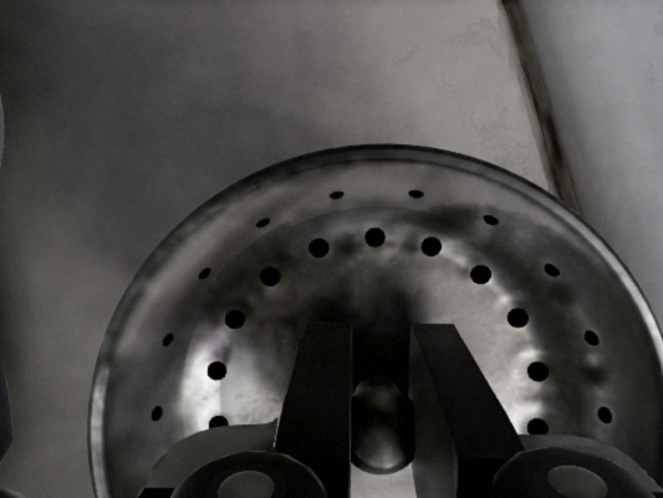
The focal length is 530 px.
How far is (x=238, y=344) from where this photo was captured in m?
0.089

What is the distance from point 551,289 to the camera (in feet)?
0.268

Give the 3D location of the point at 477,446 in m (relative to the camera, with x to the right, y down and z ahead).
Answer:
(0.013, 0.018, 0.048)

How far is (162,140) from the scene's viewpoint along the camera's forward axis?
0.460ft

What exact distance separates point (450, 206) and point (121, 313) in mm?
50

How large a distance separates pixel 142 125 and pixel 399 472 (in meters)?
0.107

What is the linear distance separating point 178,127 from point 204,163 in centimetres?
1.2

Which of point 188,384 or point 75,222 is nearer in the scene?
point 188,384

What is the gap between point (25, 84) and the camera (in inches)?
5.58

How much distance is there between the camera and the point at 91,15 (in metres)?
0.141

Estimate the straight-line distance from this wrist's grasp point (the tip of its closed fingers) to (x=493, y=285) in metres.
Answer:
0.024

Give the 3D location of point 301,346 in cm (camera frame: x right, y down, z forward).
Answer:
(-0.4, 1.4, 7.3)

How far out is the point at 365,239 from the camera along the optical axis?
0.086 meters

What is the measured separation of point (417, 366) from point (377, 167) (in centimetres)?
2.8

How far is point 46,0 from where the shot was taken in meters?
0.142

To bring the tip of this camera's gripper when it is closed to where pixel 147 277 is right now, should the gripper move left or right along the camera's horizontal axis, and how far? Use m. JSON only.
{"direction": "left", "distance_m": 0.032}

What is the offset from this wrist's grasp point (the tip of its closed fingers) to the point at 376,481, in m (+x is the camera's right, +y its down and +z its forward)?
(0.000, 0.019, 0.006)

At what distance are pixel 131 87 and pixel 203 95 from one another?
1.9 cm

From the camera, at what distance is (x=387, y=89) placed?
13.7cm

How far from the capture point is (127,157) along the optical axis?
14.1cm

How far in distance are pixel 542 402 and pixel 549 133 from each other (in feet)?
0.249

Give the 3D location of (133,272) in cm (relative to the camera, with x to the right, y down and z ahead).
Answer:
(-5.2, 0.6, 14.1)

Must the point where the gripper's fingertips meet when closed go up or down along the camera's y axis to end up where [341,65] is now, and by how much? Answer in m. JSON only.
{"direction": "up", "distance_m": 0.069}

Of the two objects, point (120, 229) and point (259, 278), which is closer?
point (259, 278)

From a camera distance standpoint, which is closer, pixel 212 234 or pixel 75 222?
pixel 212 234
